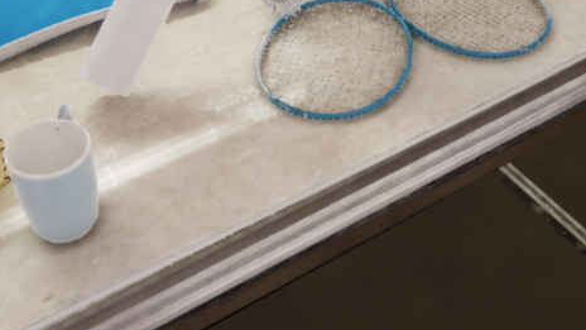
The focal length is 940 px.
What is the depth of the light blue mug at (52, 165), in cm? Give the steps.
Real span: about 12.7 cm
Opposite edges: (32, 123), (86, 232)
Apparent span = sqrt((86 - 32)^2 + (232 - 123)^2) = 122 px
Depth = focal length * real span / apparent span = 940 * 12.7 / 122 = 97.9 cm
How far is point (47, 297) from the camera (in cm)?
93.4
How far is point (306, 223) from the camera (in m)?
1.049
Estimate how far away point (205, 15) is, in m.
1.310
